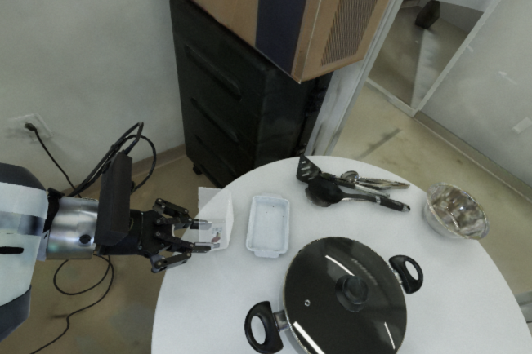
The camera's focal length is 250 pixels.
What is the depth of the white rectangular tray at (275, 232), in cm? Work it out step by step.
Actual size ~ 10.0 cm
Opposite edges: (248, 224), (289, 226)
Apparent size = sqrt((289 - 248)**2 + (226 - 224)**2) = 41 px
Distance = focal length * actual size / apparent size = 250 * 10.0 / 41 = 61.0 cm
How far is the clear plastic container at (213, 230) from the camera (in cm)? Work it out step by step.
Actual size ~ 6.2 cm
Opposite edges: (198, 219), (233, 219)
Apparent size = 233 - 198 = 35 px
Distance = focal length * actual size / apparent size = 250 * 6.2 / 35 = 44.3 cm
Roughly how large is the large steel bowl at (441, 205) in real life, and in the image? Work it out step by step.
Actual size ~ 18.1 cm
Opposite edges: (424, 208), (486, 213)
Apparent size = sqrt((486 - 424)**2 + (213 - 208)**2) = 62 px
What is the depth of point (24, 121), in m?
0.91
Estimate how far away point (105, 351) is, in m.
0.98
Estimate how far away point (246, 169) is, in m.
1.06
